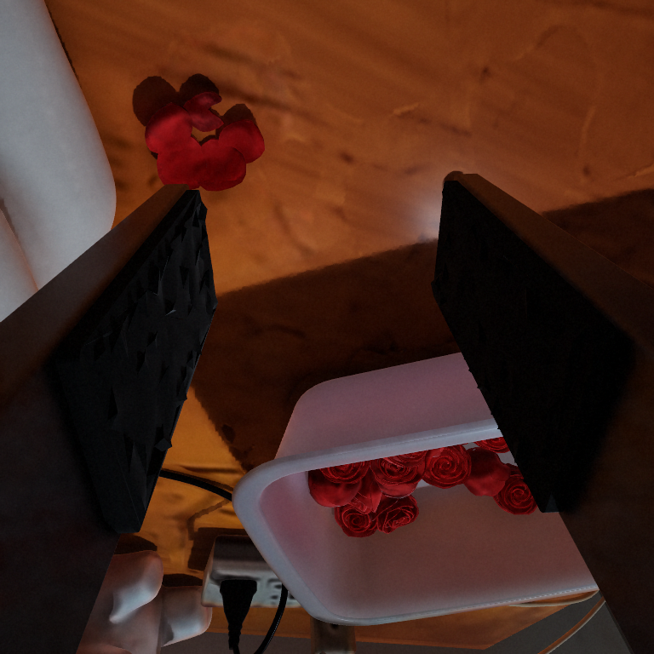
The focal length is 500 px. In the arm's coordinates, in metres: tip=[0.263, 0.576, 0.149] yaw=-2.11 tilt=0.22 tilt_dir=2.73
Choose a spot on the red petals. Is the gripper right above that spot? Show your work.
Red petals: pixel (215, 171)
Spot straight below the gripper: (303, 68)
Offset right in the image ≈ -0.035 m
Offset up in the image ≈ -0.033 m
Image right, in the arm's axes = (cos(yaw), sin(yaw)) = (cos(-2.11), sin(-2.11)) = (-0.513, -0.858)
Image up, in the arm's axes = (-sin(yaw), cos(yaw)) = (0.858, -0.513)
Move = offset right × image right + offset up × image up = -0.035 × (-0.513, -0.858) + (-0.033) × (0.858, -0.513) = (-0.010, 0.047) m
Target = tip + move = (0.263, 0.576) + (-0.010, 0.047) = (0.253, 0.623) m
Distance to move = √((-0.010)² + 0.047²) = 0.048 m
Lined up (within 0.02 m)? 0.048 ≥ 0.02, so no
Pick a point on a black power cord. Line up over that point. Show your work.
Black power cord: pixel (173, 474)
Spot straight below the gripper: (303, 68)
Offset right in the image ≈ -0.099 m
Offset up in the image ≈ -0.244 m
Image right, in the arm's axes = (cos(yaw), sin(yaw)) = (cos(-2.11), sin(-2.11)) = (-0.513, -0.858)
Image up, in the arm's axes = (-sin(yaw), cos(yaw)) = (0.858, -0.513)
Move = offset right × image right + offset up × image up = -0.099 × (-0.513, -0.858) + (-0.244) × (0.858, -0.513) = (-0.159, 0.210) m
Target = tip + move = (0.263, 0.576) + (-0.159, 0.210) = (0.104, 0.786) m
Distance to move = √((-0.159)² + 0.210²) = 0.263 m
Lined up before the move (within 0.02 m)? 0.263 ≥ 0.02, so no
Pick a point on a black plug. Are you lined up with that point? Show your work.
Black plug: pixel (233, 601)
Spot straight below the gripper: (303, 68)
Offset right in the image ≈ -0.072 m
Offset up in the image ≈ -0.357 m
Image right, in the arm's axes = (cos(yaw), sin(yaw)) = (cos(-2.11), sin(-2.11)) = (-0.513, -0.858)
Image up, in the arm's axes = (-sin(yaw), cos(yaw)) = (0.858, -0.513)
Move = offset right × image right + offset up × image up = -0.072 × (-0.513, -0.858) + (-0.357) × (0.858, -0.513) = (-0.269, 0.245) m
Target = tip + move = (0.263, 0.576) + (-0.269, 0.245) = (-0.006, 0.821) m
Distance to move = √((-0.269)² + 0.245²) = 0.364 m
Lined up (within 0.02 m)? 0.364 ≥ 0.02, so no
